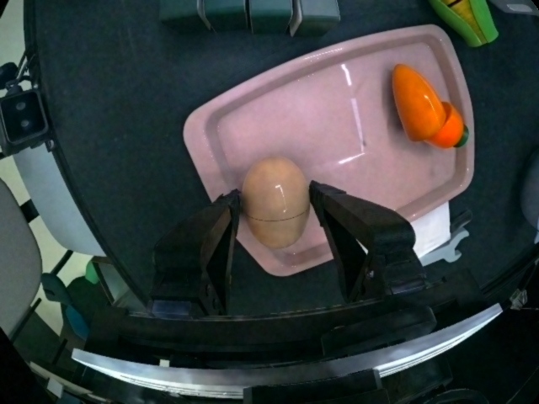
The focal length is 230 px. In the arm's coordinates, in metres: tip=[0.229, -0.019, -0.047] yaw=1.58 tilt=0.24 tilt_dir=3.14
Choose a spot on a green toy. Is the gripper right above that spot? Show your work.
Green toy: pixel (440, 8)
Where the gripper would land: (273, 183)
Gap right in the picture ≈ 0.130 m
Gap up in the picture ≈ 0.138 m
Picture right, in the arm's axes = (cos(yaw), sin(yaw)) = (cos(1.58), sin(1.58)) = (-0.009, 1.000)
Picture up, in the arm's axes = (-sin(yaw), cos(yaw)) = (-1.000, -0.009)
Move = gap right × picture right + gap up × picture up = 0.130 × (-0.009, 1.000) + 0.138 × (-1.000, -0.009) = (-0.139, 0.129) m
Target = tip + move = (0.229, -0.019) + (-0.139, 0.129) = (0.090, 0.110) m
Length of the move = √((-0.139)² + 0.129²) = 0.190 m
Lined up (within 0.02 m)? 0.190 ≥ 0.02, so no
